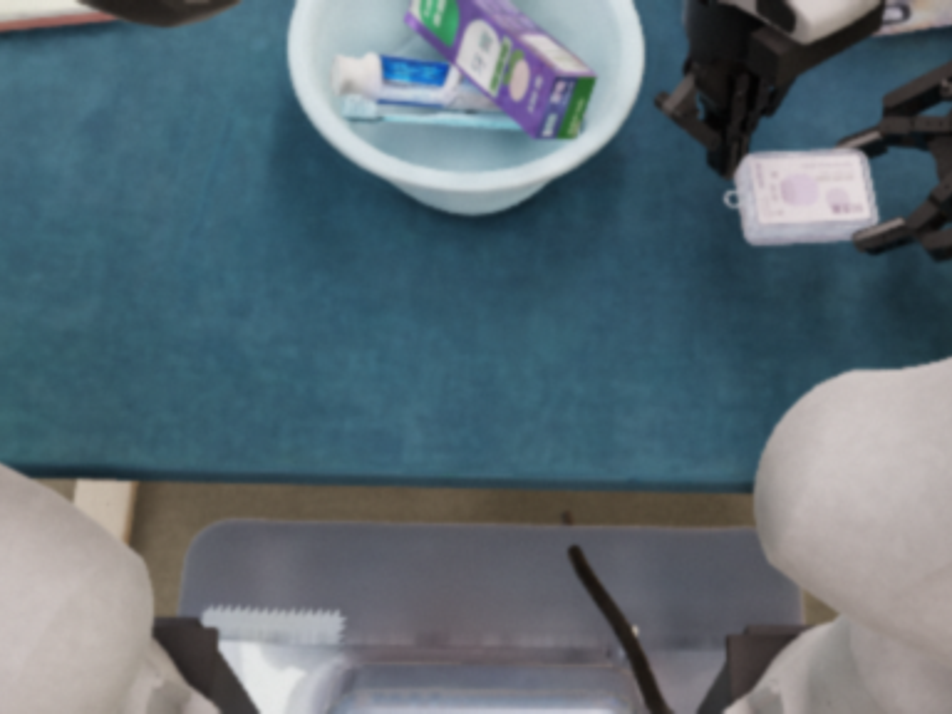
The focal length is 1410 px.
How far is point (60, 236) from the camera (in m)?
1.026
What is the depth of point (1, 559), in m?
0.526
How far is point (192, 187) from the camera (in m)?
1.054
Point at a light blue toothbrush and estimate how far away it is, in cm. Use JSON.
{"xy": [365, 110], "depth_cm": 101.6}
